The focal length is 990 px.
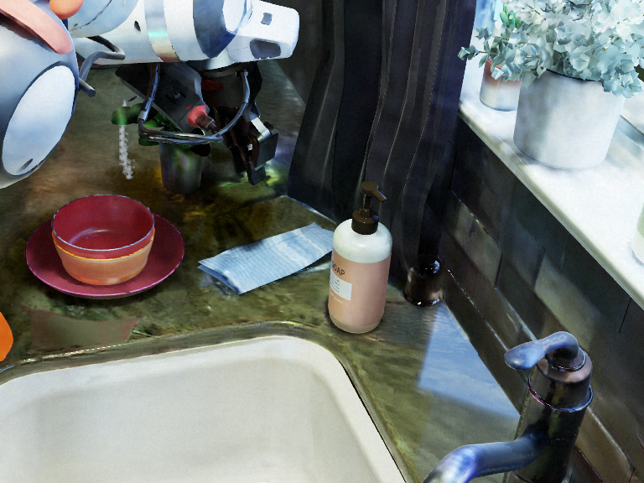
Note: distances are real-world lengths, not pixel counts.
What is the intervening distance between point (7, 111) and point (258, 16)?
0.547 m

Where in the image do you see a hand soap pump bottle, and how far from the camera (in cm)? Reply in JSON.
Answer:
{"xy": [355, 251], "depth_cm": 107.0}

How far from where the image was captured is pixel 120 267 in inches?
45.00

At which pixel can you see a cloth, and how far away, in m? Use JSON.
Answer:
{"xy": [300, 252], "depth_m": 1.237}

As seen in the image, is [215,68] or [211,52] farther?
[215,68]

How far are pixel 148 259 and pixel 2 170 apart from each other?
26.52 inches

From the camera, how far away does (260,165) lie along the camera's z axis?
1129 millimetres

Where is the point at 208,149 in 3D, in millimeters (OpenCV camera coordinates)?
(-147, -119, 1276)

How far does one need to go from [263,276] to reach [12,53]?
700 millimetres

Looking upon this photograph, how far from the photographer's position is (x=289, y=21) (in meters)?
1.036

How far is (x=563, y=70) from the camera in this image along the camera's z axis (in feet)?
2.919

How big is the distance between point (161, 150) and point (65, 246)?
241 mm

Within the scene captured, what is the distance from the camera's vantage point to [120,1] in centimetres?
68.8

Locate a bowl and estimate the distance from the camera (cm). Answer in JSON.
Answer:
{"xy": [87, 273], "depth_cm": 114.5}

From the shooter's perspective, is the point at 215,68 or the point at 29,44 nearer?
the point at 29,44

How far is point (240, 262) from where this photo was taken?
3.995 ft

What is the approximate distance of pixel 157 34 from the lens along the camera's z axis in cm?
90.0

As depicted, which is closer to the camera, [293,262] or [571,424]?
[571,424]

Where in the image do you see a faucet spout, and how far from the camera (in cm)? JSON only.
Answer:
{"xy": [506, 453], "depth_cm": 70.2}

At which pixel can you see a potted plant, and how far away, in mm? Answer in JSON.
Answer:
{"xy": [553, 116], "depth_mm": 904}

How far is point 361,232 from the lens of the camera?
42.35 inches

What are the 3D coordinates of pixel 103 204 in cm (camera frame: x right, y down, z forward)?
(-27.0, -4.6, 122.0)
